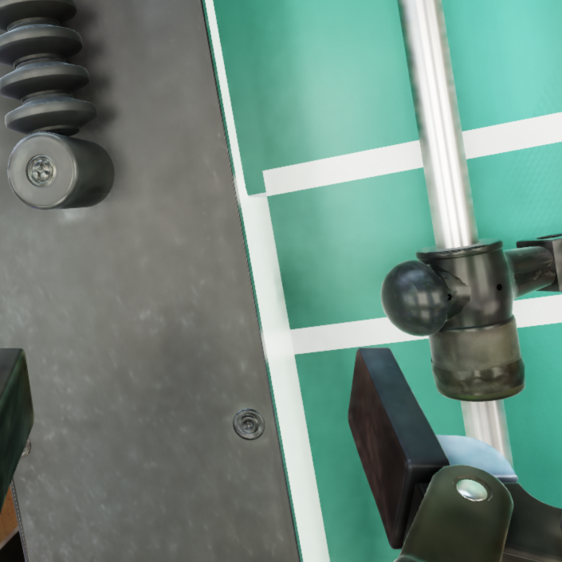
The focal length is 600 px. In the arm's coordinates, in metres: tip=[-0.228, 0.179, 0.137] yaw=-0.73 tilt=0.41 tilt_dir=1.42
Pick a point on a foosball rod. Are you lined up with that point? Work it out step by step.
Foosball rod: pixel (477, 289)
Going straight down, the gripper lands at: (239, 307)
Gap right in the image ≈ 0.085 m
Gap up in the image ≈ 0.005 m
Image right, in the arm's axes = (cos(yaw), sin(yaw)) = (cos(-0.73), sin(-0.73)) = (0.745, -0.667)
Image up, in the arm's axes = (-sin(yaw), cos(yaw)) = (0.667, 0.745)
Move = gap right × image right + gap up × image up = 0.085 × (0.745, -0.667) + 0.005 × (0.667, 0.745) = (0.067, -0.053) m
New position = tip + move = (-0.228, 0.179) + (0.067, -0.053) = (-0.161, 0.126) m
Distance to move = √(0.067² + (-0.053)²) = 0.085 m
Lined up (within 0.02 m)? 0.085 ≥ 0.02, so no
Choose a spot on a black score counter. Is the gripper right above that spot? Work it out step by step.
Black score counter: pixel (45, 155)
Going straight down, the gripper lands at: (239, 307)
Gap right in the image ≈ -0.060 m
Gap up in the image ≈ 0.054 m
Image right, in the arm's axes = (cos(yaw), sin(yaw)) = (cos(-0.73), sin(-0.73)) = (0.745, -0.667)
Image up, in the arm's axes = (-sin(yaw), cos(yaw)) = (0.667, 0.745)
Move = gap right × image right + gap up × image up = -0.060 × (0.745, -0.667) + 0.054 × (0.667, 0.745) = (-0.009, 0.080) m
New position = tip + move = (-0.228, 0.179) + (-0.009, 0.080) = (-0.237, 0.259) m
Distance to move = √((-0.009)² + 0.080²) = 0.081 m
Lined up (within 0.02 m)? 0.081 ≥ 0.02, so no
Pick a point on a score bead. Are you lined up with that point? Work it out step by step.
Score bead: pixel (48, 119)
Going straight down, the gripper lands at: (239, 307)
Gap right in the image ≈ -0.059 m
Gap up in the image ≈ 0.066 m
Image right, in the arm's axes = (cos(yaw), sin(yaw)) = (cos(-0.73), sin(-0.73)) = (0.745, -0.667)
Image up, in the arm's axes = (-sin(yaw), cos(yaw)) = (0.667, 0.745)
Move = gap right × image right + gap up × image up = -0.059 × (0.745, -0.667) + 0.066 × (0.667, 0.745) = (0.000, 0.089) m
New position = tip + move = (-0.228, 0.179) + (0.000, 0.089) = (-0.228, 0.268) m
Distance to move = √(0.000² + 0.089²) = 0.089 m
Lined up (within 0.02 m)? 0.089 ≥ 0.02, so no
